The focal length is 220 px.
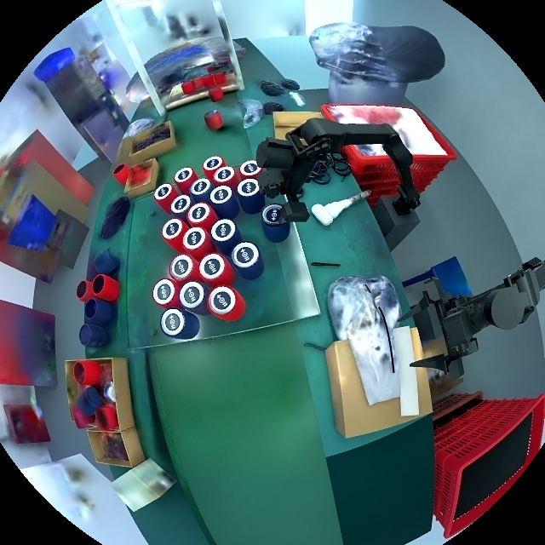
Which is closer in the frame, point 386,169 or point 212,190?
point 212,190

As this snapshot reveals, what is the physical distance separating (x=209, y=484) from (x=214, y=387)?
1.226 feet

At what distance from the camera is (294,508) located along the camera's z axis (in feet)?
1.36

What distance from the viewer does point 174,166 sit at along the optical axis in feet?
2.98

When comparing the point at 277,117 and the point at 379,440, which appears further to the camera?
the point at 277,117

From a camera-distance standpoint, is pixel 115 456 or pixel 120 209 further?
pixel 120 209

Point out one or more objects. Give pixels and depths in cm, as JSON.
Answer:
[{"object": "brown cardboard box", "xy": [338, 353], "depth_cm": 51.6}, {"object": "blue cylinder", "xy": [99, 335], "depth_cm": 61.7}]

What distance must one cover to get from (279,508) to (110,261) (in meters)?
1.07

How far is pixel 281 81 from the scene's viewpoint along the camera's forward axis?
1.18 meters

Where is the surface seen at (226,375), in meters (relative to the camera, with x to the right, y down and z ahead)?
(-0.134, 0.305, 0.594)

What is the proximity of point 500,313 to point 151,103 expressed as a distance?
2269 millimetres

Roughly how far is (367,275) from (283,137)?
73.3cm

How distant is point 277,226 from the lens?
0.60m

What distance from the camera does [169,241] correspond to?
63.0cm

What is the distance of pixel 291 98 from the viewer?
42.04 inches

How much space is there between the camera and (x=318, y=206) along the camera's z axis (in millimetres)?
718

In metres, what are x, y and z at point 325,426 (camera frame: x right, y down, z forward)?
(0.154, 0.444, 0.519)

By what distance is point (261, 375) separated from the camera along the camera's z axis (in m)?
0.59
